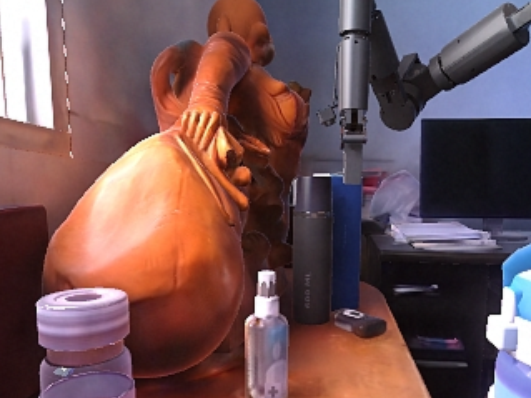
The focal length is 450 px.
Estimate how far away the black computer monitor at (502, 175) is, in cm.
136.1
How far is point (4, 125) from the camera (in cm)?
48.5
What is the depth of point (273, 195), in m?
0.802
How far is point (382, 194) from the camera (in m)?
1.472
